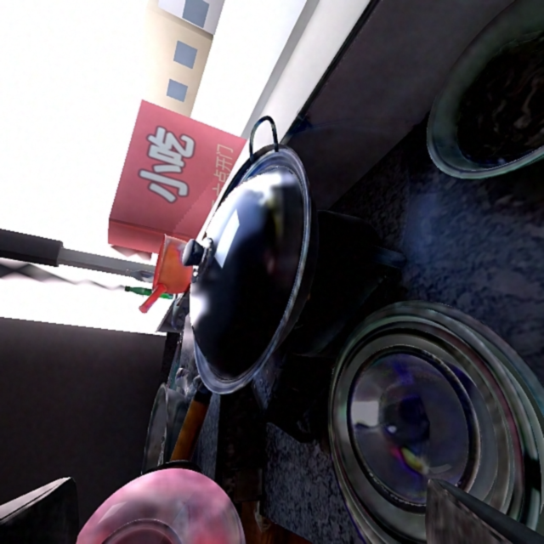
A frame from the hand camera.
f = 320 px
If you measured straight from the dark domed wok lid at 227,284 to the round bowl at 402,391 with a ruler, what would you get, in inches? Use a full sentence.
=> Between the dark domed wok lid at 227,284 and the round bowl at 402,391, the distance is 9.4 inches.
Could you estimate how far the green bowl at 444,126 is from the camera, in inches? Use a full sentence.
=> The green bowl at 444,126 lies at roughly 15.5 inches from the camera.
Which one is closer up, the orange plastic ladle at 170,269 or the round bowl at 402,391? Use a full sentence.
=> Weighing the orange plastic ladle at 170,269 against the round bowl at 402,391 for camera distance, the nearer is the round bowl.
